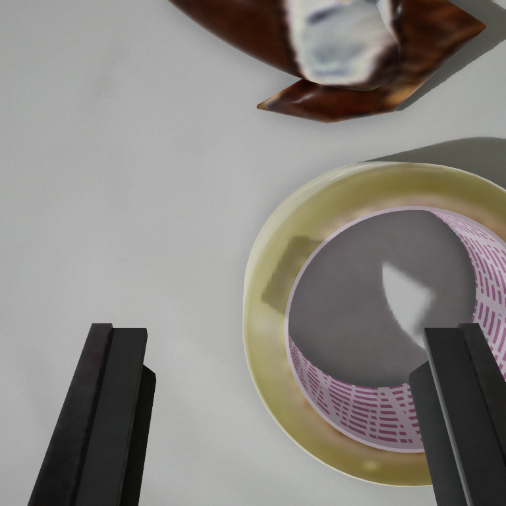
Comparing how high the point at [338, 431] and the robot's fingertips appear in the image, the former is lower.
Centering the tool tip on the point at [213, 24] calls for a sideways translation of 2.0cm to the left.
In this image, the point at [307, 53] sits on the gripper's right.
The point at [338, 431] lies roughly 6.6cm from the fingertips.
